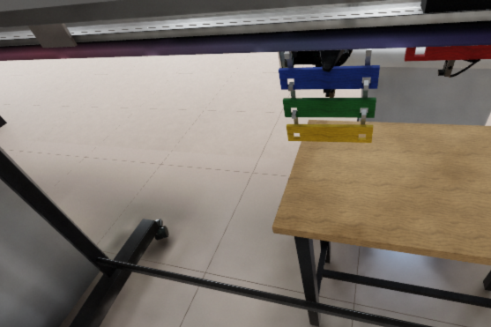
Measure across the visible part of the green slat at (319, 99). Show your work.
True span ≈ 16.0 cm
Endpoints: (282, 99), (376, 99)
Span in the image = 376 - 282 = 94 px
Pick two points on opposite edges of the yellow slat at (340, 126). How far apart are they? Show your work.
True span ≈ 15.9 cm
Endpoints: (286, 126), (372, 126)
Span in the image = 372 - 286 = 86 px
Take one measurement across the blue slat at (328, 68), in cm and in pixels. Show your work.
True span ≈ 16.0 cm
Endpoints: (278, 69), (379, 68)
Span in the image = √((379 - 278)² + (69 - 68)²) = 101 px
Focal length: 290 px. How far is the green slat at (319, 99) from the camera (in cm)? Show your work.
Distance = focal length · true span / span in the image = 290 · 16.0 / 94 = 49.4 cm
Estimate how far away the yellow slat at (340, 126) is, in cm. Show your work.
Distance = focal length · true span / span in the image = 290 · 15.9 / 86 = 53.6 cm
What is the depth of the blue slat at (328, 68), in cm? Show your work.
Distance = focal length · true span / span in the image = 290 · 16.0 / 101 = 45.9 cm
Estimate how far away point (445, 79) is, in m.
0.910
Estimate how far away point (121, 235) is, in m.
1.427
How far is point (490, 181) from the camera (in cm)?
56.5
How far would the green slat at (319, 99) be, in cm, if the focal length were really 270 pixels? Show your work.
Distance = focal length · true span / span in the image = 270 · 16.0 / 94 = 46.0 cm
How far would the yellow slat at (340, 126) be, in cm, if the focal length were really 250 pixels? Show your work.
Distance = focal length · true span / span in the image = 250 · 15.9 / 86 = 46.2 cm
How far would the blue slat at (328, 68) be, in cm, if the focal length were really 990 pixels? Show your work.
Distance = focal length · true span / span in the image = 990 · 16.0 / 101 = 156.8 cm
